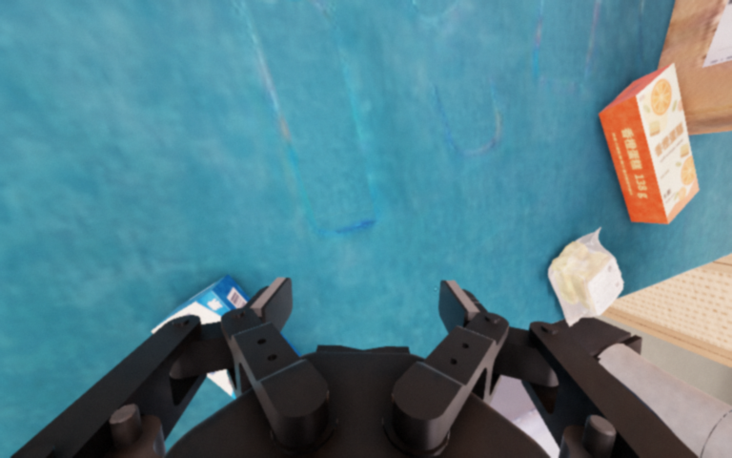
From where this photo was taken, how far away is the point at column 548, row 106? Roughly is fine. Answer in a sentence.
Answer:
The depth is 0.36m.
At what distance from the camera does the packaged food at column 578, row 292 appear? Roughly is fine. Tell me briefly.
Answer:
Roughly 0.38m from the viewpoint.
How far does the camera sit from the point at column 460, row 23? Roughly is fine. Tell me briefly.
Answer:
Somewhere near 0.30m.
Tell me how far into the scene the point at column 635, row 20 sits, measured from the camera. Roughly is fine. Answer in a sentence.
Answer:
The camera is 0.38m from the point at column 635, row 20.
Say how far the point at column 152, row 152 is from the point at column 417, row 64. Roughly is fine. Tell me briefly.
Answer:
Looks like 0.28m.
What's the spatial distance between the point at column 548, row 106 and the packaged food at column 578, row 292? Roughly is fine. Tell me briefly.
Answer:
Estimated: 0.28m.
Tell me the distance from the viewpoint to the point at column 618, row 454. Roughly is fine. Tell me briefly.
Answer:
Close to 0.06m.
